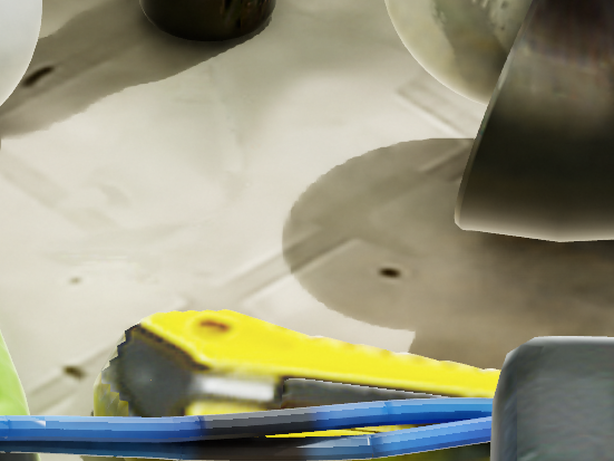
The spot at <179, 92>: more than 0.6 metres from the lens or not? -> Yes.
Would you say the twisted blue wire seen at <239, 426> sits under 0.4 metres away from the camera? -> No.
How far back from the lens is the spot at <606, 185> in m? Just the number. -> 1.066
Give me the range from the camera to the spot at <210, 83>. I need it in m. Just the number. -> 1.153
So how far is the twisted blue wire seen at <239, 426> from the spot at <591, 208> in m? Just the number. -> 0.092
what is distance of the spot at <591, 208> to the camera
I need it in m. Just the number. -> 1.072
